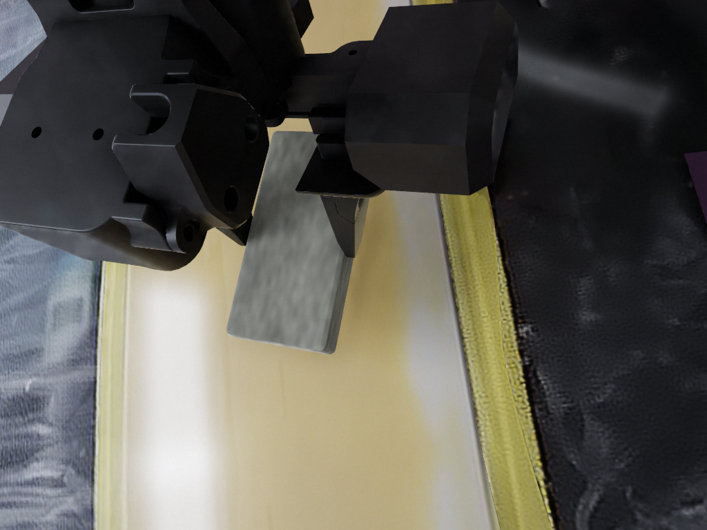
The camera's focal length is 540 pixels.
### Looking at this photo, what's the depth of pixel column 354, row 146?
a. 8.1 centimetres
b. 15.1 centimetres
c. 2.3 centimetres
d. 4.3 centimetres
b.

### Give me the depth of pixel column 252, row 104.
a. 27.9 centimetres
b. 15.2 centimetres
b.

### Q: distance between pixel column 438, row 90 and pixel column 354, row 146?
a. 11.3 centimetres
b. 2.7 centimetres
c. 23.1 centimetres
d. 5.5 centimetres
b.

### How far apart are pixel column 427, row 21 and pixel column 252, row 104 in real space, point to point?
a. 5.8 centimetres
b. 3.7 centimetres
a.

### At what distance from the camera does pixel column 427, row 21 appear?
a. 16.1 centimetres
b. 11.0 centimetres
c. 23.6 centimetres
a.

